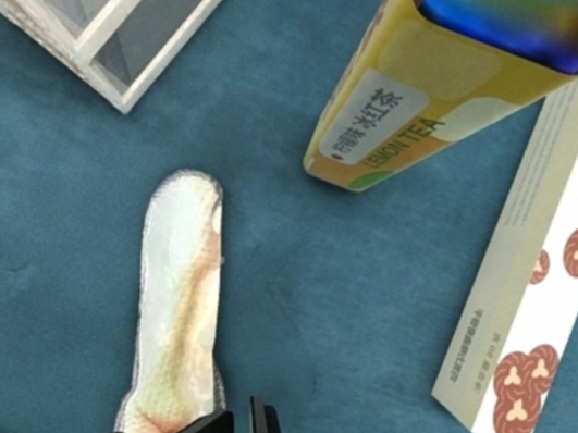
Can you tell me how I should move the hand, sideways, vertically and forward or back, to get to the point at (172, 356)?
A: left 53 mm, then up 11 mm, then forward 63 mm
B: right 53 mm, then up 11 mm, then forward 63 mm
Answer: A
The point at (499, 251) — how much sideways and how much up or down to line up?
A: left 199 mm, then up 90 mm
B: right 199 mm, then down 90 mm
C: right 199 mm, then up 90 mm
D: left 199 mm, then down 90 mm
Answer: C
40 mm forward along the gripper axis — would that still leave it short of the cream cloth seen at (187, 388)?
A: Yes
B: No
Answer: A
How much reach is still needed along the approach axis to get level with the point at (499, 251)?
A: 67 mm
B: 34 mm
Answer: A
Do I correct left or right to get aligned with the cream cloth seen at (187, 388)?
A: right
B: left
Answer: B
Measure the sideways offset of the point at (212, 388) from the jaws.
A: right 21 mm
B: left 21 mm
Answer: B
